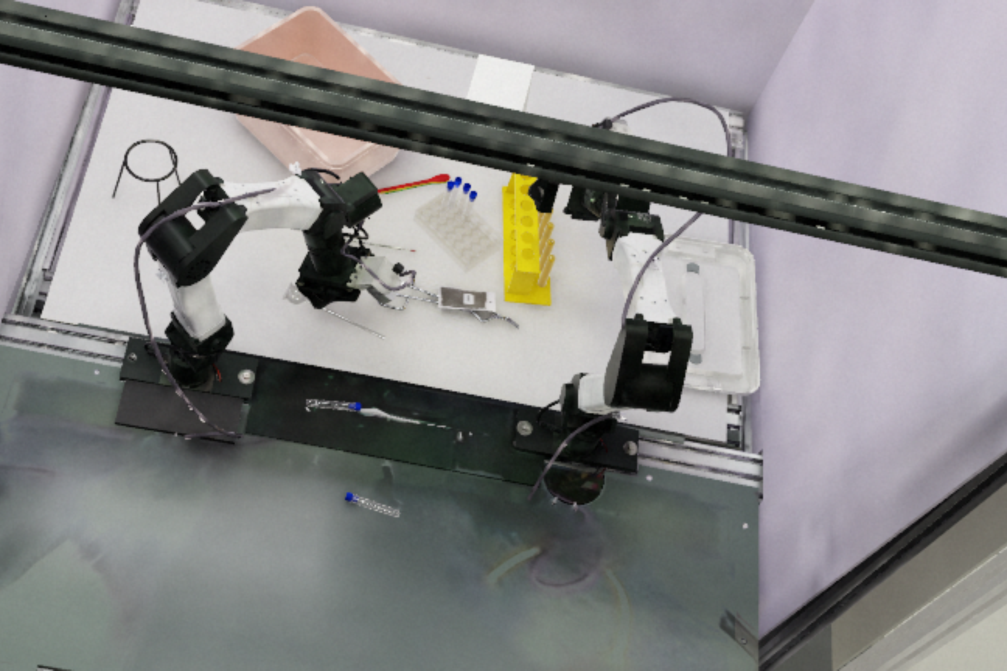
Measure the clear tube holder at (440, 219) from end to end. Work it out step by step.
Physical size ≈ 14.1 cm
Edges: (429, 200), (487, 259)
Size in the image = sqrt((487 - 429)^2 + (259 - 200)^2) = 83 px
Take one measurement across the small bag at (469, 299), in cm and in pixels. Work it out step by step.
Physical size ≈ 9.4 cm
Edges: (438, 296), (495, 303)
Size in the image = sqrt((495 - 438)^2 + (303 - 296)^2) = 57 px
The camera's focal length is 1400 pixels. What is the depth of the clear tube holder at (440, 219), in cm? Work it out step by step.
Depth = focal length * physical size / size in the image = 1400 * 14.1 / 83 = 237.8 cm
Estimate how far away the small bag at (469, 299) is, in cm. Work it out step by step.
Depth = focal length * physical size / size in the image = 1400 * 9.4 / 57 = 230.9 cm
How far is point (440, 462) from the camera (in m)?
2.147
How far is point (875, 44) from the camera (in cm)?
210.3
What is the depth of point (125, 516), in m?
2.011
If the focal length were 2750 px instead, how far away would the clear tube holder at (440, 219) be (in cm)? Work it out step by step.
Depth = focal length * physical size / size in the image = 2750 * 14.1 / 83 = 467.2 cm
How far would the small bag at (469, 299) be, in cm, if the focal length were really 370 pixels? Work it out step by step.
Depth = focal length * physical size / size in the image = 370 * 9.4 / 57 = 61.0 cm
